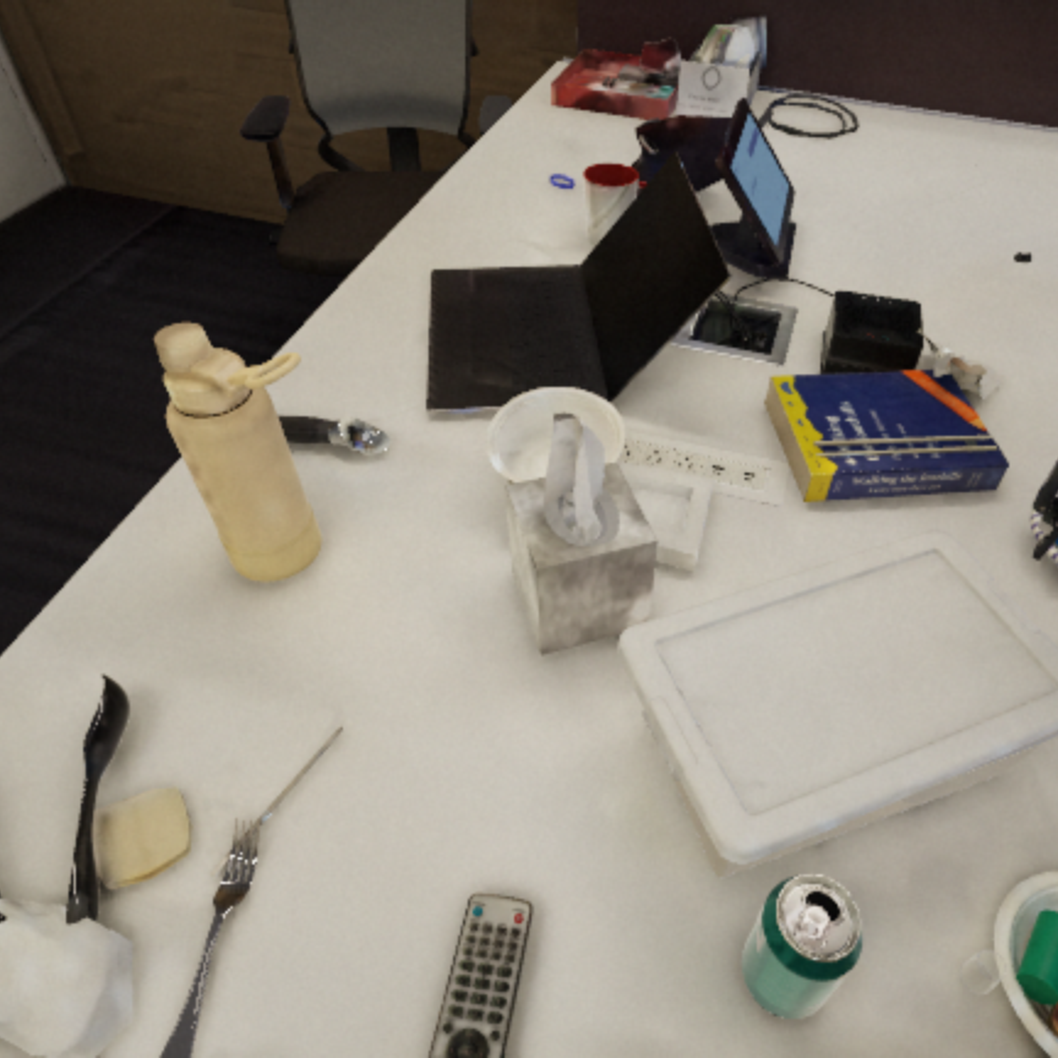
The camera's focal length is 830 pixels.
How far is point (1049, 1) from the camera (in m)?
1.645
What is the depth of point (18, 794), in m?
0.687
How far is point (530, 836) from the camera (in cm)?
68.1
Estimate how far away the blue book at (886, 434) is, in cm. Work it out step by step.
True size: about 25.1 cm
Edges: (778, 439), (989, 431)
Size in the image = sqrt((989 - 778)^2 + (439 - 431)^2) = 211 px
Distance = focal length * true size / size in the image = 830 * 25.1 / 211 = 98.7 cm
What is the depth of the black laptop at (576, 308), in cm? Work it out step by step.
True size: about 40.8 cm
Edges: (426, 382), (717, 241)
Size in the image = sqrt((717 - 426)^2 + (382 - 241)^2) = 323 px
Distance = focal length * true size / size in the image = 830 * 40.8 / 323 = 104.8 cm
